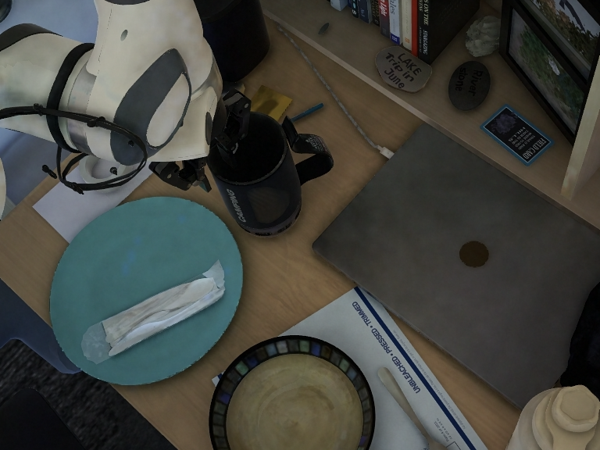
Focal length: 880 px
The distance from the camera to the dark grey laptop at (471, 283) is 1.129m.
Measured from the camera, the card at (525, 137) is 1.205m away.
Seen from the camera, the spot at pixel (267, 373) lies at a depth of 1.105m.
